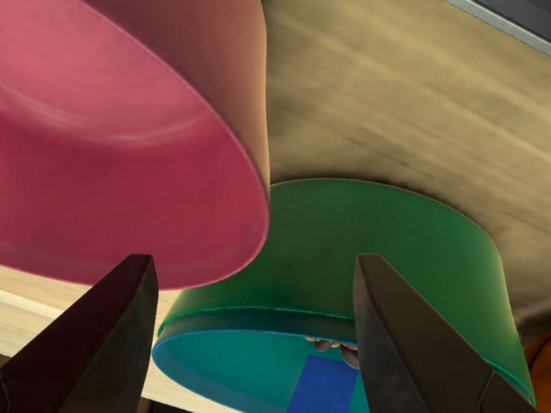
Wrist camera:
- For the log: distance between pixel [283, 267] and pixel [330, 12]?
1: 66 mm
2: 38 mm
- 1
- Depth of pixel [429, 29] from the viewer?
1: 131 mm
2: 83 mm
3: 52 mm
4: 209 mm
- 1
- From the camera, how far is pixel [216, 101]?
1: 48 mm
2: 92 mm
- 2
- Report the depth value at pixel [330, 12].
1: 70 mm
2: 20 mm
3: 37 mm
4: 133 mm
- 4
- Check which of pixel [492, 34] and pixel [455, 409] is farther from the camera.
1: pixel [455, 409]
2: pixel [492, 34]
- 2
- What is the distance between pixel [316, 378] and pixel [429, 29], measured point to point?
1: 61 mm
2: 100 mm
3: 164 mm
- 3
